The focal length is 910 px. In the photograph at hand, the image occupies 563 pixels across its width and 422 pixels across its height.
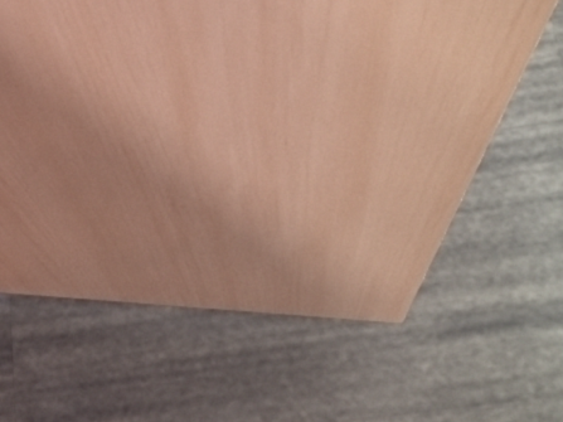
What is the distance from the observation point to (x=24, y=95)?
1.290ft

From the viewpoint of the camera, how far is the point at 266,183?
47.1 cm

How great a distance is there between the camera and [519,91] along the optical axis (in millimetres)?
825

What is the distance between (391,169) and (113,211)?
0.169 m

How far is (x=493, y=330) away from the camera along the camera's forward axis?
0.749 meters

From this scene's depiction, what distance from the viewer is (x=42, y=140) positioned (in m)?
0.437

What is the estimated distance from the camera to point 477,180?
2.610ft

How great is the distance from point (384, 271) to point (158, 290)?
18.1 cm

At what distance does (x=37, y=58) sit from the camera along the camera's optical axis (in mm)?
363

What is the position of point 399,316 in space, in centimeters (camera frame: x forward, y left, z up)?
(69.7, -8.7, -8.0)

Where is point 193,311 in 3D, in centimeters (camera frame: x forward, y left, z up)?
(75.5, 7.4, -8.4)

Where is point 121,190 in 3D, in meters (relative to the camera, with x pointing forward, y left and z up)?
(0.493, 0.088, 0.011)

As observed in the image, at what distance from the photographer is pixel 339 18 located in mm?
327

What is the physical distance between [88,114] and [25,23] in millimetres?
75

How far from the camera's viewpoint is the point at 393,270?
1.940 feet
